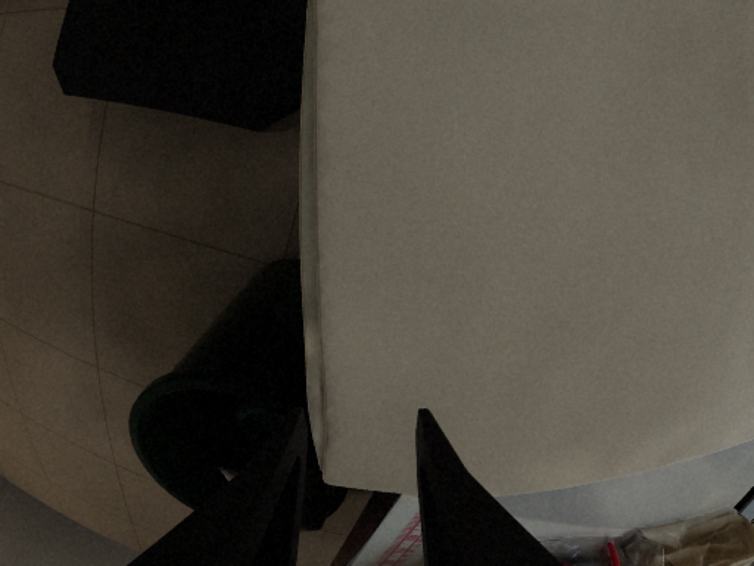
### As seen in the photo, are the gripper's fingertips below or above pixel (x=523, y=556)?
Above

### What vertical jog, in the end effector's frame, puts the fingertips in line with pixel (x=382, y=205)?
Up 0.050 m

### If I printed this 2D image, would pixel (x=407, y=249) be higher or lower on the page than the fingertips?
Higher

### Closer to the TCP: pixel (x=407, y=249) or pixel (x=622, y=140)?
Pixel (x=407, y=249)

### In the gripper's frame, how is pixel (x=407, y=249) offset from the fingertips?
Right 0.016 m, then up 0.034 m, then forward 0.053 m

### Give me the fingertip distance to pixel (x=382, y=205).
0.075 m

